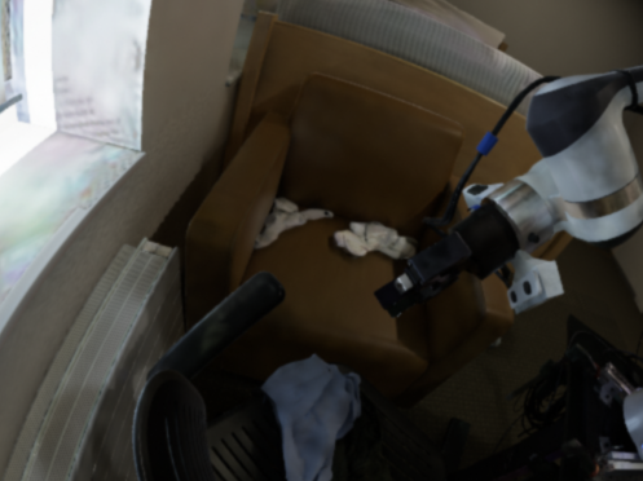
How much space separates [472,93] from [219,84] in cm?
88.8

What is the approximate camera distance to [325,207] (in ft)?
4.002

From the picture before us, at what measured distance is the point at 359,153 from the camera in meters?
1.113

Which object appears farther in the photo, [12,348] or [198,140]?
[198,140]

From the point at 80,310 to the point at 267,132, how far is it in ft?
2.406

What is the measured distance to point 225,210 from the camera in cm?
74.5

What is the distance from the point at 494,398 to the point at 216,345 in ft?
4.671

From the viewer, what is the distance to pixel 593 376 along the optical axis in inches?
22.59

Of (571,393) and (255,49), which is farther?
(255,49)

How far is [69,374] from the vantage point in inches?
18.41

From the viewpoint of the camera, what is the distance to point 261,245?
1019 millimetres

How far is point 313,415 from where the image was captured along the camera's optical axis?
61.2cm

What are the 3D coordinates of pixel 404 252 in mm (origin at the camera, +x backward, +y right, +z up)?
(-1150, 274, -40)

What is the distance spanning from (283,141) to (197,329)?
0.725m

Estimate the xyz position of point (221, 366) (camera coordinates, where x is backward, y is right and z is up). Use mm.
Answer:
(-1060, -325, -400)

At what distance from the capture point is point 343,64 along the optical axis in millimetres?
1148

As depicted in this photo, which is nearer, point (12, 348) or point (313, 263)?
point (12, 348)
